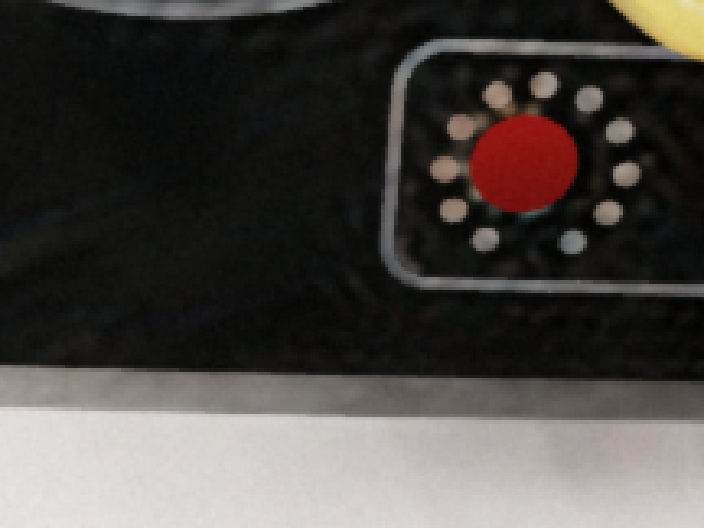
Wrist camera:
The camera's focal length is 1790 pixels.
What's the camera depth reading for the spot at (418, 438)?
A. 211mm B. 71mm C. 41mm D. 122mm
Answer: A
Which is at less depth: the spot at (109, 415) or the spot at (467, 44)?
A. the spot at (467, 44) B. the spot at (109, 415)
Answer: A
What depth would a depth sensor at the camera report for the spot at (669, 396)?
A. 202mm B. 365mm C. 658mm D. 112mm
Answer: A
